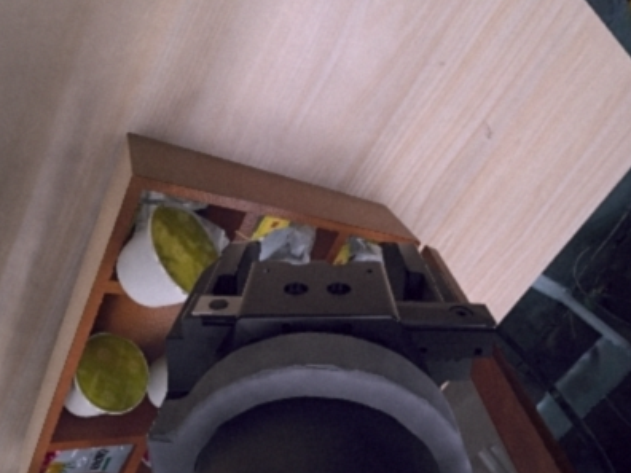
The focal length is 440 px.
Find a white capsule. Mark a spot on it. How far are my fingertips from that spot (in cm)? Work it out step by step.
Where the fingertips would meet: at (318, 245), depth ≈ 19.9 cm
White capsule: at (155, 277), depth ≈ 19.6 cm
Forward = object depth − fingertip depth = 19.6 − 19.9 = -0.3 cm
Right of the fingertips ≈ -7.3 cm
Down from the fingertips ≈ 1.4 cm
Straight-line distance = √(forward² + right² + down²) = √((-0.3)² + (-7.3)² + 1.4²) = 7.4 cm
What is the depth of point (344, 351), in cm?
8.2
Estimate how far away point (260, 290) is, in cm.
10.2
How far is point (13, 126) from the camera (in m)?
0.21
